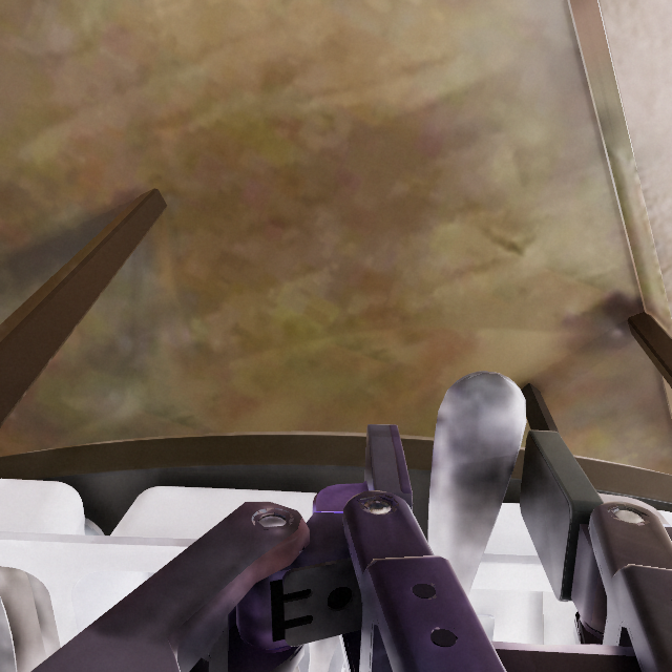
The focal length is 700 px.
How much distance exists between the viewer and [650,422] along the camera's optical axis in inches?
41.72

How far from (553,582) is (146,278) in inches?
35.49

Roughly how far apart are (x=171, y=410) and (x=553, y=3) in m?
0.751

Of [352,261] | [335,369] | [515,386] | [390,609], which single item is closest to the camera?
[390,609]

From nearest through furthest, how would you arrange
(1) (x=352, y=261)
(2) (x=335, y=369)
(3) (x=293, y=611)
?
(3) (x=293, y=611), (1) (x=352, y=261), (2) (x=335, y=369)

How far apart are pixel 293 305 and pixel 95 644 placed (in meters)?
0.908

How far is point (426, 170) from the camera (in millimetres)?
904

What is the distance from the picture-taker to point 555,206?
0.920 m

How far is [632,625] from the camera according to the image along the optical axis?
0.094 meters

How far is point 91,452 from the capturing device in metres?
0.232

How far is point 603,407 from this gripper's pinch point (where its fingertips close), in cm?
95.9

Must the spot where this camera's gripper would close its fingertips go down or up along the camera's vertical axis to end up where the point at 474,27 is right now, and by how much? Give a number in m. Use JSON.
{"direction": "up", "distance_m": 0.394}

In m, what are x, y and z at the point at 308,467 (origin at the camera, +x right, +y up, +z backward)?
(-0.009, -0.041, -0.218)

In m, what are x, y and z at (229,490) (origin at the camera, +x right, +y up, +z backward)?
(-0.032, -0.047, -0.214)

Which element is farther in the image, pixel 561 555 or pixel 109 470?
pixel 109 470

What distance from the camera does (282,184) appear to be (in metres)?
0.916

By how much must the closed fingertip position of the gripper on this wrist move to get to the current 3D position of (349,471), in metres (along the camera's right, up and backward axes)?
(-0.025, -0.011, -0.049)

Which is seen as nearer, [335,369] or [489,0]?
[489,0]

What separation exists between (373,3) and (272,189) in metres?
0.253

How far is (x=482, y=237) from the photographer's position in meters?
0.941

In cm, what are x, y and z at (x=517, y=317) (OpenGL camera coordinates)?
(25.5, 2.6, -99.0)

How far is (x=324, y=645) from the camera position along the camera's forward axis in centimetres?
24.0

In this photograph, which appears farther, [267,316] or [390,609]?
[267,316]

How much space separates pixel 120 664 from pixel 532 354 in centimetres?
98.1

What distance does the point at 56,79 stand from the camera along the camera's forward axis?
867 mm

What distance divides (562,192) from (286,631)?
88.3 cm

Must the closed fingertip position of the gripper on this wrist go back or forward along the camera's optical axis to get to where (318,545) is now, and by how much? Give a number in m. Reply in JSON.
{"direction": "back", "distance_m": 0.050}
